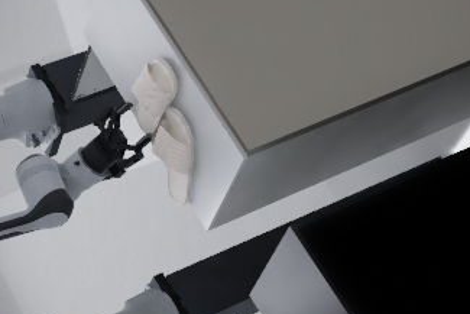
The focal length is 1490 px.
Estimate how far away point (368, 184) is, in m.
4.411
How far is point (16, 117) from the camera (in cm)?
380.8
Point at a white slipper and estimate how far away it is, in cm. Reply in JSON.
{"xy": [151, 87], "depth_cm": 330.0}
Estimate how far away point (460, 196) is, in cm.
323.4
